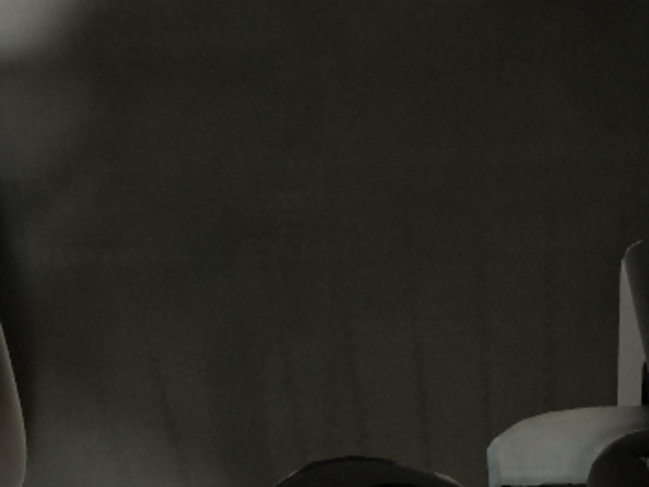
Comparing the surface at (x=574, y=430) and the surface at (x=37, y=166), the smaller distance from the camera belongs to the surface at (x=574, y=430).
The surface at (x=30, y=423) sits 23.8 centimetres from the camera.
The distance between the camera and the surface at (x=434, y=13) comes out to 18.5 centimetres.
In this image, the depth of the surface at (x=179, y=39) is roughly 18.8 centimetres.
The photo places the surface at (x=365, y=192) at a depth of 20.4 centimetres.
